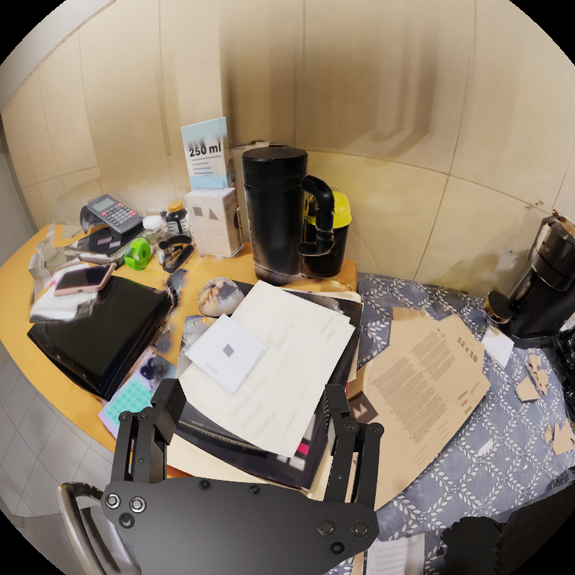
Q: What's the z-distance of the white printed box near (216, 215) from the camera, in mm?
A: 464 millimeters
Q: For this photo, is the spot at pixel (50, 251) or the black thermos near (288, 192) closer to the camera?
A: The black thermos near (288, 192)
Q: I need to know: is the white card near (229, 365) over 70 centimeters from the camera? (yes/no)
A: No
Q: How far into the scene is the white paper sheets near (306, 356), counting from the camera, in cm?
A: 30.9 centimeters
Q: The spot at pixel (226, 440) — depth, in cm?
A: 24.2 centimeters
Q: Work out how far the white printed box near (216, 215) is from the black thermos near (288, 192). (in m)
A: 0.189 meters
